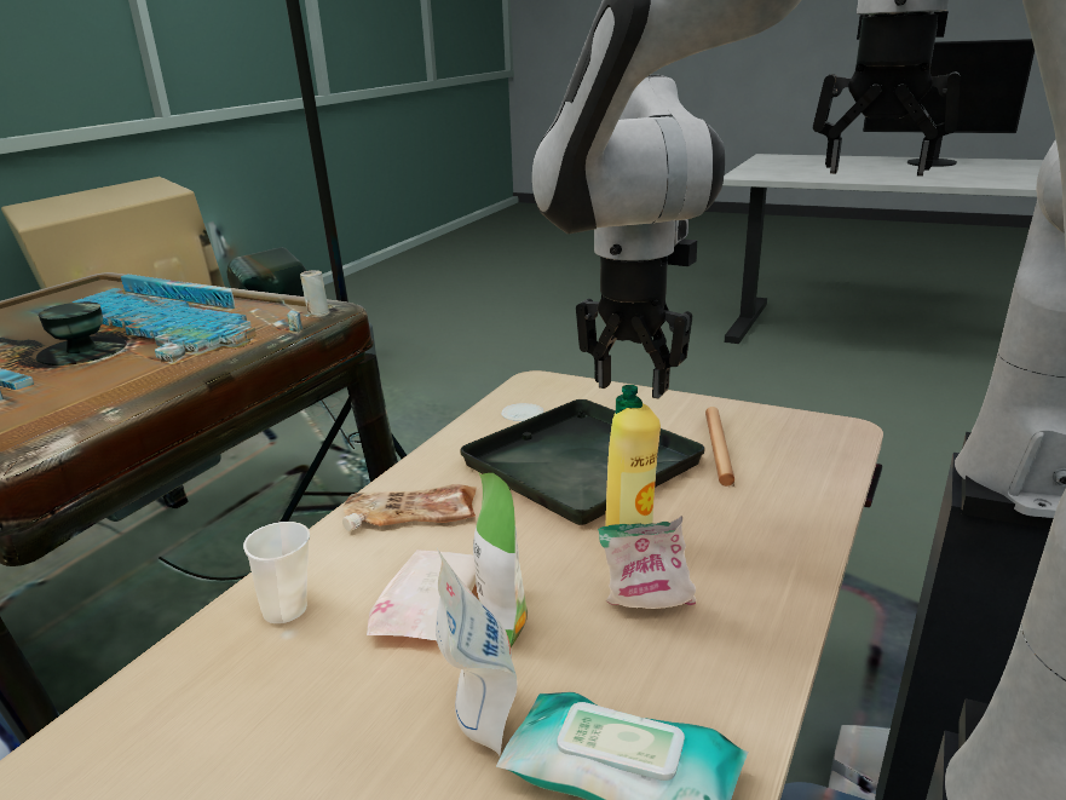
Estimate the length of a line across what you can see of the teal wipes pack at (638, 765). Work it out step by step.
Real span ≈ 20.3 cm
Edge pixels: (514, 733), (734, 791)
Apparent span = √((734 − 514)² + (791 − 733)²) = 228 px
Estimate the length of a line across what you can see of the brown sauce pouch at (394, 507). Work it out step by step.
Real span ≈ 18.4 cm
Edge pixels: (345, 512), (471, 501)
Apparent span = √((471 − 345)² + (512 − 501)²) = 126 px
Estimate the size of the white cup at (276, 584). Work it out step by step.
Real span ≈ 12.0 cm
Edge pixels: (276, 522), (276, 623)
Apparent span = 623 − 522 = 101 px
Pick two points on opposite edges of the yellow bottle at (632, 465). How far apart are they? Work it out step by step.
Real span ≈ 5.8 cm
Edge pixels: (608, 463), (655, 467)
Apparent span = √((655 − 608)² + (467 − 463)²) = 47 px
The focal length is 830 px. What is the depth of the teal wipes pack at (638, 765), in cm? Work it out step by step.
Distance = focal length × real span ÷ apparent span = 830 × 20.3 ÷ 228 = 73.9 cm
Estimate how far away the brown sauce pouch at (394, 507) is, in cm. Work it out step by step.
Distance = focal length × real span ÷ apparent span = 830 × 18.4 ÷ 126 = 121.2 cm
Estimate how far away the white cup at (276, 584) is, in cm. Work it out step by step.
Distance = focal length × real span ÷ apparent span = 830 × 12.0 ÷ 101 = 98.6 cm
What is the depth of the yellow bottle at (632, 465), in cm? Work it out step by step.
Distance = focal length × real span ÷ apparent span = 830 × 5.8 ÷ 47 = 102.4 cm
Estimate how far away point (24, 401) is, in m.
1.53
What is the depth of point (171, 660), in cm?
94.1
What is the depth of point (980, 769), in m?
0.53
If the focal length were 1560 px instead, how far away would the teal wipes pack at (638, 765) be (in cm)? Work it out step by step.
Distance = focal length × real span ÷ apparent span = 1560 × 20.3 ÷ 228 = 138.9 cm
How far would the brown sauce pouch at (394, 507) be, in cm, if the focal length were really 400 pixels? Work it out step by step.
Distance = focal length × real span ÷ apparent span = 400 × 18.4 ÷ 126 = 58.4 cm
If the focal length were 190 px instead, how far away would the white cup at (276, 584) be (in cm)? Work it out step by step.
Distance = focal length × real span ÷ apparent span = 190 × 12.0 ÷ 101 = 22.6 cm
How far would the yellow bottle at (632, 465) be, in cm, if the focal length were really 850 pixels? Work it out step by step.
Distance = focal length × real span ÷ apparent span = 850 × 5.8 ÷ 47 = 104.9 cm
